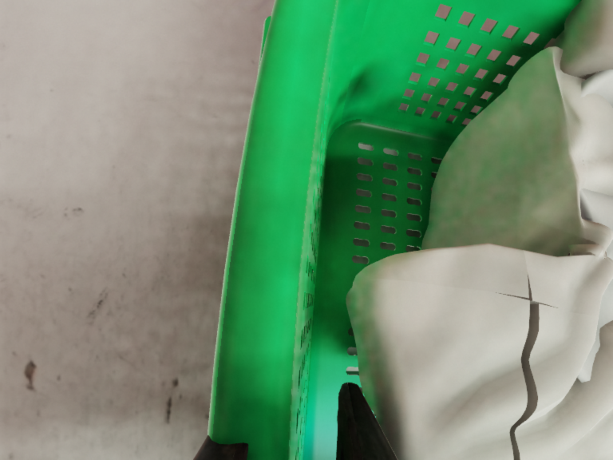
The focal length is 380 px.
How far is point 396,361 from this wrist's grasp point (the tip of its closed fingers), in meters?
0.028

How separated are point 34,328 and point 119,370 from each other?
0.038 metres

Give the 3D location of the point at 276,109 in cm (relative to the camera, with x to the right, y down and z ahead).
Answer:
(-0.7, -2.9, 9.2)

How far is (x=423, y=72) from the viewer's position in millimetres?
181

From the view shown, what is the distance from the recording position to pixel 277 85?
0.305 ft

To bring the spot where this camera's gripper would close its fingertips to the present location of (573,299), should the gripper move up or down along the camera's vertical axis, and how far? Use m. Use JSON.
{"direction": "up", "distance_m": 0.026}

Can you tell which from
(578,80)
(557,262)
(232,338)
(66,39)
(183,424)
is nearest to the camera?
(232,338)

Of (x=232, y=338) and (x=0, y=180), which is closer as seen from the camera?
(x=232, y=338)

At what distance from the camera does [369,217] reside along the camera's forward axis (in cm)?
20.4

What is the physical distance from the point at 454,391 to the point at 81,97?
19.6cm

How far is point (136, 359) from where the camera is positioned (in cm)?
16.5

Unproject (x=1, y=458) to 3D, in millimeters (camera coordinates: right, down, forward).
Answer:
(-116, 87, 146)

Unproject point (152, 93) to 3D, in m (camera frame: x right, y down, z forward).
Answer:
(-0.077, -0.068, 0.190)

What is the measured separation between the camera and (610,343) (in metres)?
0.112

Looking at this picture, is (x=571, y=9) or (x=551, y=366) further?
(x=571, y=9)

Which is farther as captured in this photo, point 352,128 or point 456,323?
point 352,128

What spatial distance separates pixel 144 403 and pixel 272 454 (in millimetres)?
110

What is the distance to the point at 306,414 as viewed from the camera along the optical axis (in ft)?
0.564

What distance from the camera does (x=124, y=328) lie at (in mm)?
166

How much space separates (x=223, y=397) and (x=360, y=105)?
0.541 ft

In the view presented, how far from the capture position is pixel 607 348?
11.2 centimetres

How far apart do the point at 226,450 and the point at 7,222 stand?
15.0 cm

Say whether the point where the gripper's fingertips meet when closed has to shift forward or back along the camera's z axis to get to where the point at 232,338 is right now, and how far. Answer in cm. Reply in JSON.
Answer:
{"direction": "back", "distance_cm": 2.2}

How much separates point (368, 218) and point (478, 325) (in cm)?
11.3

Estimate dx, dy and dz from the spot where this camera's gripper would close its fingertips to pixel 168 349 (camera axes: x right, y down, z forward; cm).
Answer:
(-5.9, 0.8, 6.9)

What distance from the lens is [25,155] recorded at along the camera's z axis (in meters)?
0.169

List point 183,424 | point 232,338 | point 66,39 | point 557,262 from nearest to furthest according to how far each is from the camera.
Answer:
point 232,338 < point 557,262 < point 183,424 < point 66,39
